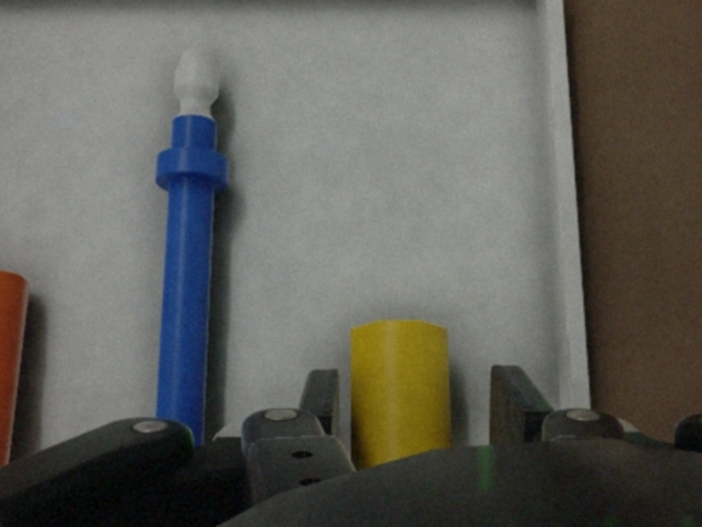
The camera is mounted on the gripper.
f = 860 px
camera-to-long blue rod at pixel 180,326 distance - 18 cm
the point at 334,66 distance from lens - 21 cm
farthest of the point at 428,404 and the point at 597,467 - The point at 428,404
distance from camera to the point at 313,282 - 19 cm
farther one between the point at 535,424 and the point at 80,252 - The point at 80,252
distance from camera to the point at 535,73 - 21 cm
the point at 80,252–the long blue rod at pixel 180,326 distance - 4 cm
